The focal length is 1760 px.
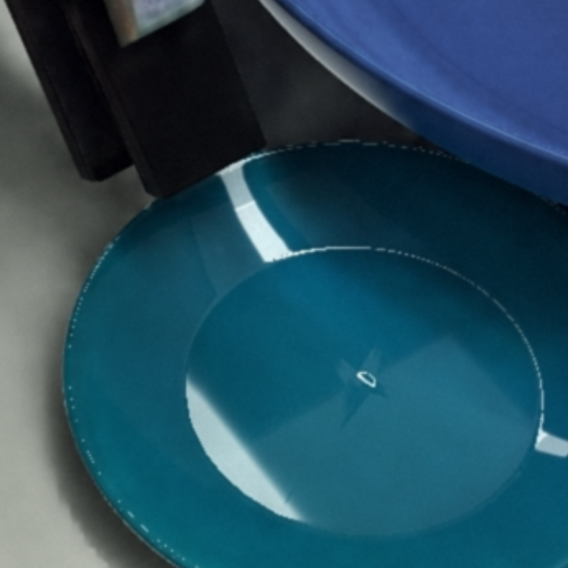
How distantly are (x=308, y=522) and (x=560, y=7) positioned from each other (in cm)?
13.0

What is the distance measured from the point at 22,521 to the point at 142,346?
3.6cm

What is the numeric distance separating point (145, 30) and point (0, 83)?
7.5cm

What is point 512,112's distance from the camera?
1.091 ft

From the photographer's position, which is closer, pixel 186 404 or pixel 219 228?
pixel 186 404

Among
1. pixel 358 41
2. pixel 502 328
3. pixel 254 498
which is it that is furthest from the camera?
pixel 358 41

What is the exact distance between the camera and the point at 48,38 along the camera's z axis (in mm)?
302

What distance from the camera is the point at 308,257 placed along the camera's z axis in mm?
311

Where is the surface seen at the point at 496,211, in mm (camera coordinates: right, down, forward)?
(38, -13, 312)

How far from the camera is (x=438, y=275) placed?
0.31m

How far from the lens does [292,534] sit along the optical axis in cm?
27.4

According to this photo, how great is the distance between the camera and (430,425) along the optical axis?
11.36 inches

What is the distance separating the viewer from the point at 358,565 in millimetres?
269

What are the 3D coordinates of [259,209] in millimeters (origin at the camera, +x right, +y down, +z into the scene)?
(-4, -13, 313)

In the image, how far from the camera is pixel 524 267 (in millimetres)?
307

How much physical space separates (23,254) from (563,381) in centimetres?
9.7

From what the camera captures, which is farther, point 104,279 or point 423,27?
point 423,27
